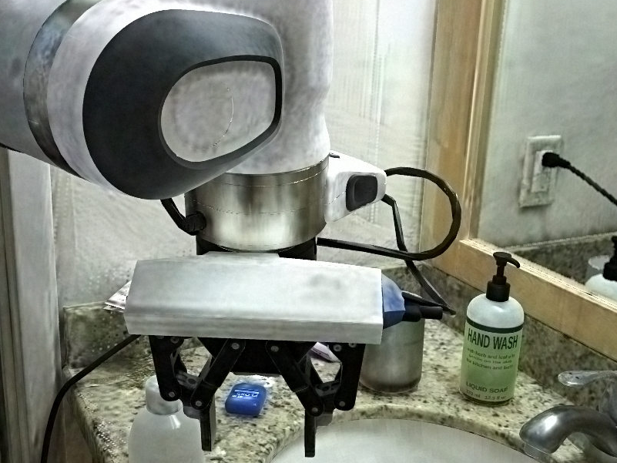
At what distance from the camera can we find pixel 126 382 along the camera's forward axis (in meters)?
0.979

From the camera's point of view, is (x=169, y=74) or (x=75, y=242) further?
(x=75, y=242)

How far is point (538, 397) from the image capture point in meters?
0.989

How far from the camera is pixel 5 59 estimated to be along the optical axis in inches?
14.41

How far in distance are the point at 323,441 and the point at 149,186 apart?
0.646 m

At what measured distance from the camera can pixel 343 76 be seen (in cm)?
109.7

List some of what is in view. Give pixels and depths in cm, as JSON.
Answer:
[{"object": "black power cord", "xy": [117, 348], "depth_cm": 96.5}, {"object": "green soap pump bottle", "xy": [479, 384], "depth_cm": 95.5}, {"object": "blue dental floss box", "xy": [245, 398], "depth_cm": 91.6}]

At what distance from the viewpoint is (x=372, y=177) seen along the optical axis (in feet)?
1.635

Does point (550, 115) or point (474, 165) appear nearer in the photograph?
point (550, 115)

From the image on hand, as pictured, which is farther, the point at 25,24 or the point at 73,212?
the point at 73,212

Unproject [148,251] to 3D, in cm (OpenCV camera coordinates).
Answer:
(-21.0, 2.6, 103.5)

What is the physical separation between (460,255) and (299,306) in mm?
768

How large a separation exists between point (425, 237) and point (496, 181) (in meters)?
0.169

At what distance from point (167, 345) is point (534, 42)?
684mm

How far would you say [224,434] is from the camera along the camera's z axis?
2.868 feet

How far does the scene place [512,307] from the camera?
36.85 inches

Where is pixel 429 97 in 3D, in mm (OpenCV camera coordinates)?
(178, -198, 1172)

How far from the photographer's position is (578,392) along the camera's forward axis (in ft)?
3.170
